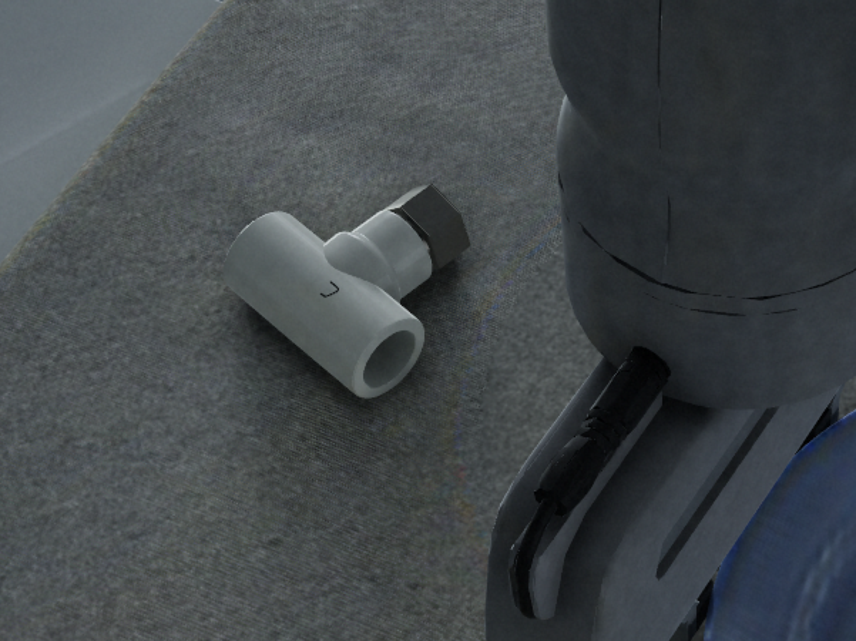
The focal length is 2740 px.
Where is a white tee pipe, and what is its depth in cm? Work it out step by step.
Location: (332, 287)
Edge pixels: (291, 341), (423, 185)
Apparent size = sqrt((423 - 291)^2 + (341 - 185)^2) = 204 px
True size ≈ 6.5 cm
Depth = focal length * true size / apparent size = 2740 * 6.5 / 204 = 87.3 cm
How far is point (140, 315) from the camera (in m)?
0.85
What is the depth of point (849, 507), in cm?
78.5
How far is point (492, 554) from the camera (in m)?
0.66
